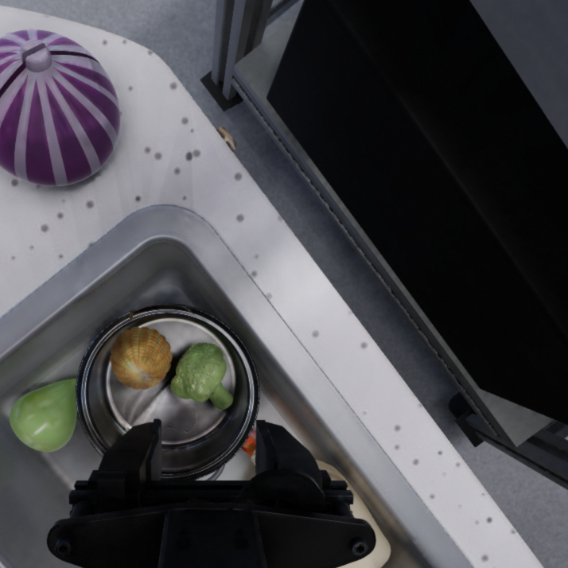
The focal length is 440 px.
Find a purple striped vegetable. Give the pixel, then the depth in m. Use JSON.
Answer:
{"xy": [39, 99], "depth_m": 0.136}

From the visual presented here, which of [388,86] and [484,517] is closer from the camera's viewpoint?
[484,517]

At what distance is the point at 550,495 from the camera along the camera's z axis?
2.872ft

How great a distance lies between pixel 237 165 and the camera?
0.649 feet

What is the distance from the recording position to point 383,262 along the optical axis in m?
0.588

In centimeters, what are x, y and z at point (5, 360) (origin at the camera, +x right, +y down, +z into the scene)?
(-12.8, 3.5, 17.8)

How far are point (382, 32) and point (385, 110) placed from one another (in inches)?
2.08

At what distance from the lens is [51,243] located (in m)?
0.182

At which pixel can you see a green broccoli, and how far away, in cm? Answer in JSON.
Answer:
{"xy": [198, 372], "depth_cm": 22.8}

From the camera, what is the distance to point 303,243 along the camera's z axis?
773mm

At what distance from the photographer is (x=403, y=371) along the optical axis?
0.814 metres

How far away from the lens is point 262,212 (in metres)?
0.200

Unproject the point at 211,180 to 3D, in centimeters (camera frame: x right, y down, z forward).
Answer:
(-3.4, -4.5, 19.6)

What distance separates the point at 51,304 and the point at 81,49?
101 mm

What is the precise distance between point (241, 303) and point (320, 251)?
23.25 inches

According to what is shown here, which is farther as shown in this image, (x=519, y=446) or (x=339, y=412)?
(x=519, y=446)

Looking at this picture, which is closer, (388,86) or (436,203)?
(388,86)

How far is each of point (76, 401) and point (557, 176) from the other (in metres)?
0.379

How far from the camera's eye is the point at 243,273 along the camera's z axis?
19.7 cm

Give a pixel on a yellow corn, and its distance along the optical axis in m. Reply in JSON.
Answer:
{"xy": [134, 355], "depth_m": 0.216}
